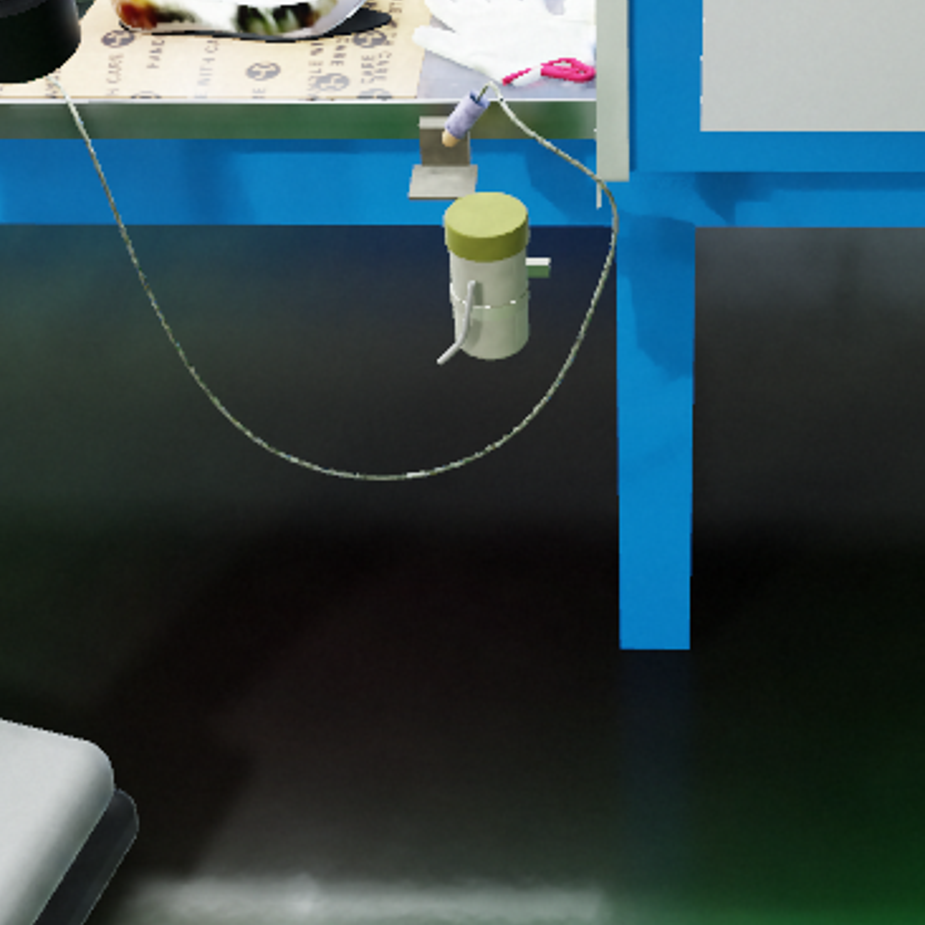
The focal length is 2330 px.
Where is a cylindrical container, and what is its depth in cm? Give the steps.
Location: (476, 236)
Edges: (490, 192), (507, 356)
Apparent size = √((507 − 490)² + (356 − 192)²) = 165 px
True size ≈ 15.2 cm
Distance = focal length × true size / apparent size = 2330 × 15.2 / 165 = 214.6 cm
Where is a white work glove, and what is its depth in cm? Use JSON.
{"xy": [506, 41], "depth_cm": 219.9}
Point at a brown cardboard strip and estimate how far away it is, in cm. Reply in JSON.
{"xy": [375, 59], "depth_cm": 220.1}
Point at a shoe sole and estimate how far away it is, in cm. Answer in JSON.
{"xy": [173, 3], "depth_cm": 223.6}
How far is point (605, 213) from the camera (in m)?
2.347
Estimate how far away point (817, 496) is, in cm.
291.7
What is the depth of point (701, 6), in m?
2.005
